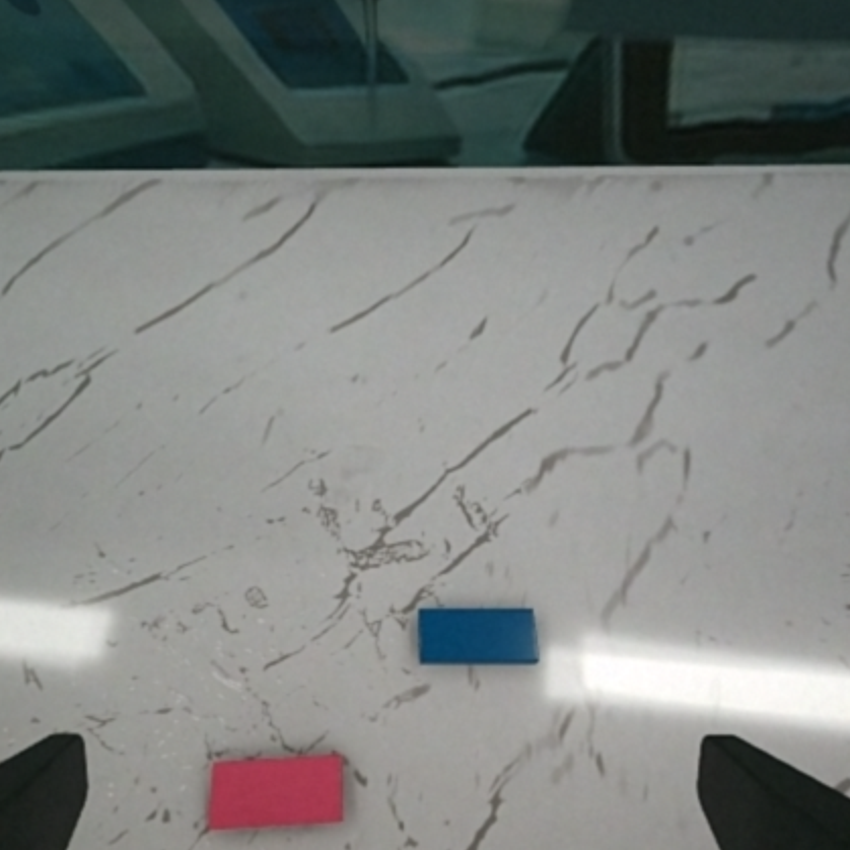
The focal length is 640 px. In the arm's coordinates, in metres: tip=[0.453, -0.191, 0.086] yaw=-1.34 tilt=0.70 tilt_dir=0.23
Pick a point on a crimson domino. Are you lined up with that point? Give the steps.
Crimson domino: pixel (248, 788)
Where the gripper would land if lowered vertically: (385, 790)
Gap right in the image ~ -0.045 m
Gap up in the image ~ 0.001 m
Image right, in the arm's axes = (cos(yaw), sin(yaw)) = (cos(-1.34), sin(-1.34)) = (0.229, -0.973)
Image up, in the arm's axes = (-sin(yaw), cos(yaw)) = (0.973, 0.229)
Move = gap right * image right + gap up * image up = -0.045 * (0.229, -0.973) + 0.001 * (0.973, 0.229) = (-0.009, 0.044) m
Goal = tip + move = (0.453, -0.191) + (-0.009, 0.044) = (0.444, -0.147) m
Length of the move = sqrt((-0.009)**2 + 0.044**2) = 0.045 m
Lined up (within 0.02 m)? 0.045 >= 0.02, so no
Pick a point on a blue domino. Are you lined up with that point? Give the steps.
Blue domino: pixel (465, 646)
Where the gripper would land if lowered vertically: (385, 790)
Gap right in the image ~ 0.030 m
Gap up in the image ~ 0.046 m
Image right, in the arm's axes = (cos(yaw), sin(yaw)) = (cos(-1.34), sin(-1.34)) = (0.229, -0.973)
Image up, in the arm's axes = (-sin(yaw), cos(yaw)) = (0.973, 0.229)
Move = gap right * image right + gap up * image up = 0.030 * (0.229, -0.973) + 0.046 * (0.973, 0.229) = (0.052, -0.019) m
Goal = tip + move = (0.453, -0.191) + (0.052, -0.019) = (0.505, -0.210) m
Length of the move = sqrt(0.052**2 + (-0.019)**2) = 0.055 m
Lined up (within 0.02 m)? 0.055 >= 0.02, so no
